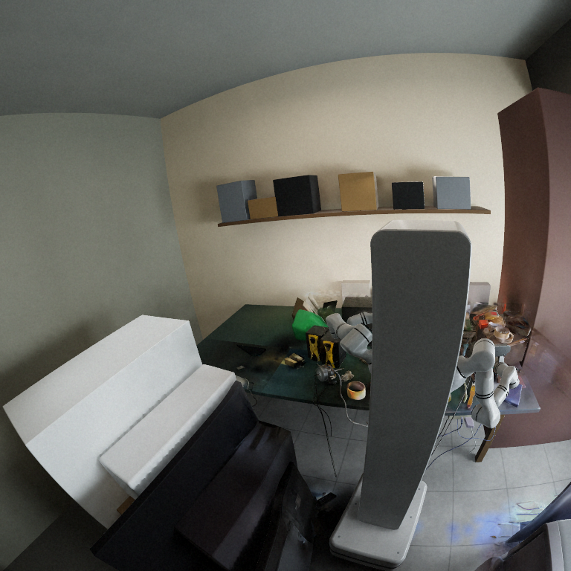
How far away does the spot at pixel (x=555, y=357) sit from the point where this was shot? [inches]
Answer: 42.1 inches
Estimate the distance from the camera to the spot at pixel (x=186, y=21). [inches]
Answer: 33.1 inches
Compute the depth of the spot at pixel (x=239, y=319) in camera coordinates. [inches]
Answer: 89.4 inches
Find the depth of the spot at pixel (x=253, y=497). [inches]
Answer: 34.7 inches
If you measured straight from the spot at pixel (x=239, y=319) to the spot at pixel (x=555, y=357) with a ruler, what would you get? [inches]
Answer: 90.7 inches
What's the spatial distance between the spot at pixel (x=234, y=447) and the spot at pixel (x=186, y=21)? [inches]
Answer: 80.0 inches
